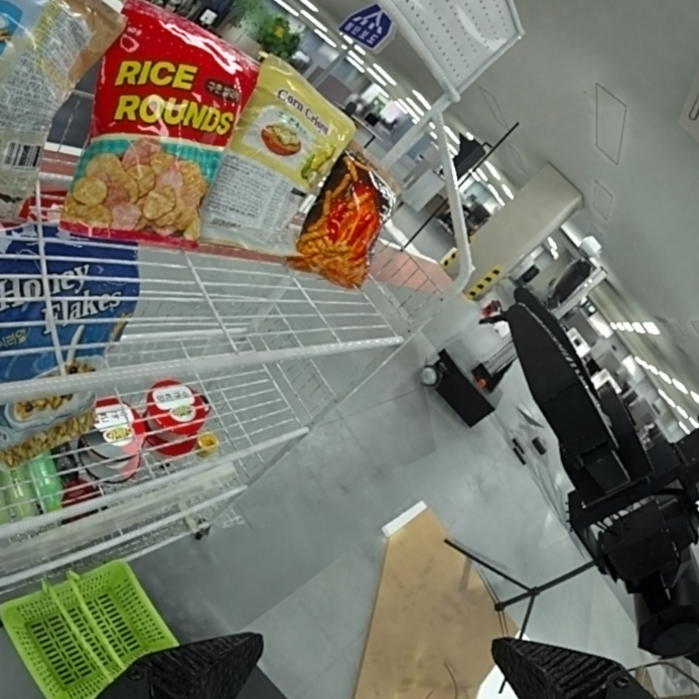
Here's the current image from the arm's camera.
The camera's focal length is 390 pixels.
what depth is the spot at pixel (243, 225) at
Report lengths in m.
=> That's 0.427m.
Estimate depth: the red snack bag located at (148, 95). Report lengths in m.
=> I'd estimate 0.247m.
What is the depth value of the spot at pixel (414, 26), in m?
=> Close to 0.382m.
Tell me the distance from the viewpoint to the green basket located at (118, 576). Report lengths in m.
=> Approximately 0.707m.
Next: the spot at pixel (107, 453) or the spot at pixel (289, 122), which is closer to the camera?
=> Looks like the spot at pixel (289, 122).
